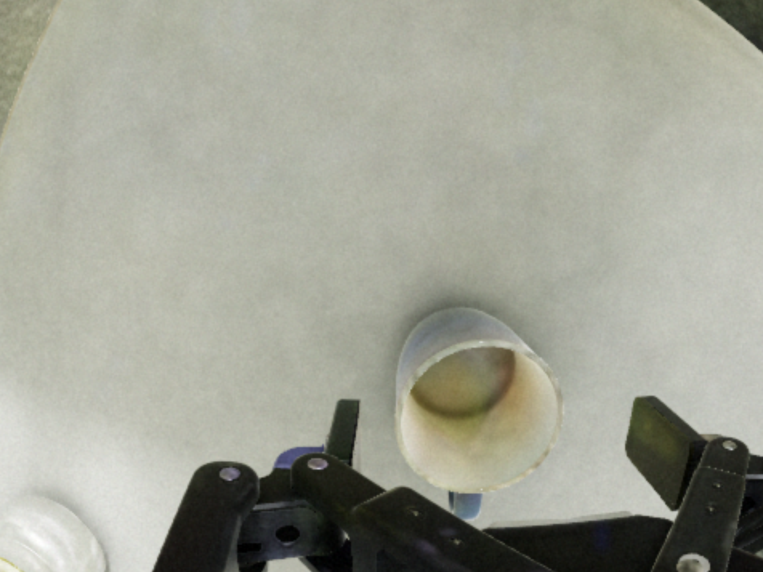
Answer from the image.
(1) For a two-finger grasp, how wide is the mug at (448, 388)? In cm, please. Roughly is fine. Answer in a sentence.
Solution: The width of the mug at (448, 388) is 6 centimeters.
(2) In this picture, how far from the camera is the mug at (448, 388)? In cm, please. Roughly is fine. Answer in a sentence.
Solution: Relative to the camera, the mug at (448, 388) sits at a depth of 24 centimeters.
